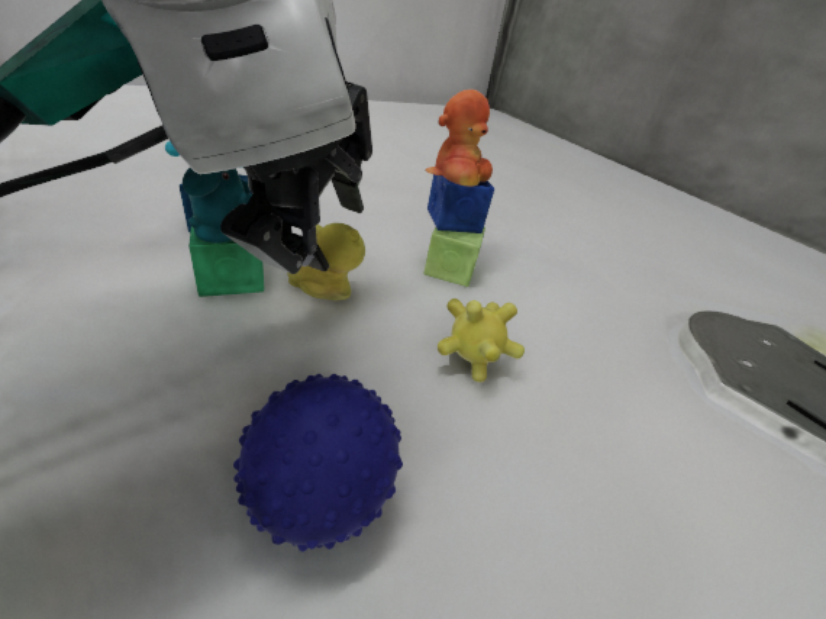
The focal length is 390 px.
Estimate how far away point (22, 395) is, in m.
0.25
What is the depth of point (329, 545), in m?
0.19
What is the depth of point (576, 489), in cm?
27.1
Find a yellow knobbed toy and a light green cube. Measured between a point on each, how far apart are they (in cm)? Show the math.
Yellow knobbed toy: at (478, 323), depth ≈ 31.3 cm
Light green cube: at (445, 255), depth ≈ 42.6 cm
Gap in the image plane ≈ 7.2 cm
Depth gap = 42.6 − 31.3 = 11.3 cm
Straight-line distance = √(gap in the image plane² + depth gap²) = √(7.2² + 11.3²) = 13.4 cm
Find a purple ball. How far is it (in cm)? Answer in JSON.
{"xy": [323, 468], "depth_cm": 17.2}
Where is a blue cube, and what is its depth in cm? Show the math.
Position in the image: (474, 200)
Opposite edges: (456, 231), (462, 185)
Apparent size = √((462 − 456)² + (231 − 185)²) = 46 px
Physical size ≈ 5.0 cm
Distance from the camera = focal length × physical size ÷ apparent size = 390 × 5.0 ÷ 46 = 42.4 cm
